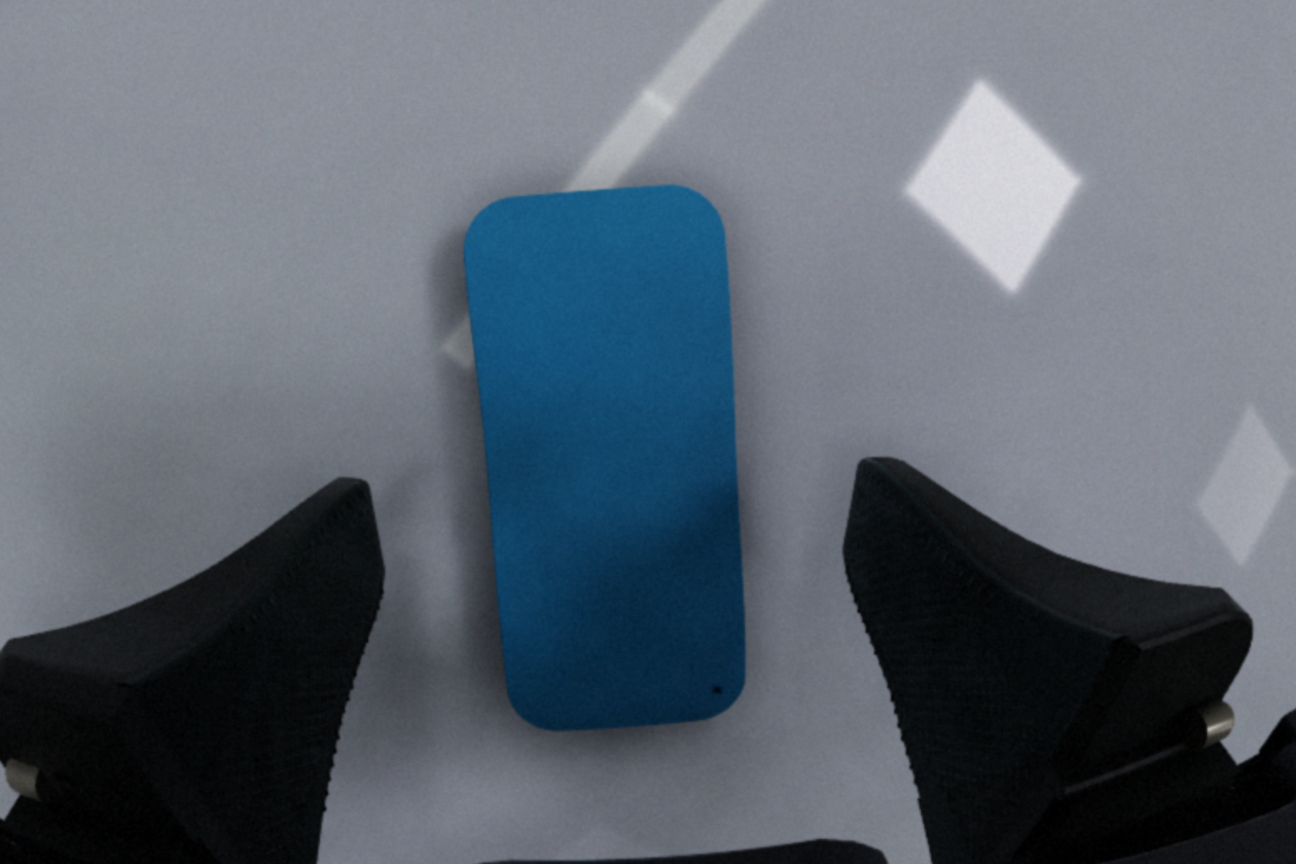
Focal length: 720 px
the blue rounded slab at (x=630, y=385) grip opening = 47 mm.
